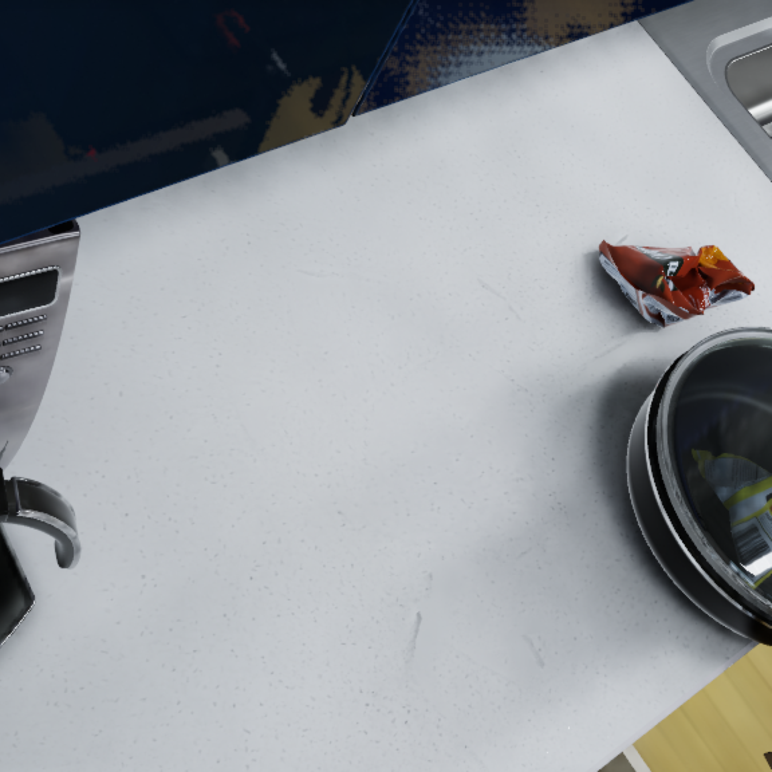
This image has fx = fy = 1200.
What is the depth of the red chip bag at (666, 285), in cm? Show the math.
Real span ~ 11.8 cm
Endpoints: (619, 283), (754, 289)
Apparent span = sqrt((754 - 619)**2 + (289 - 283)**2) = 135 px
Depth = focal length * real span / apparent span = 1200 * 11.8 / 135 = 104.9 cm
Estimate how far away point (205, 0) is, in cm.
23.4
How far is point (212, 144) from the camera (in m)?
0.287
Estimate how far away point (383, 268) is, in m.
1.047
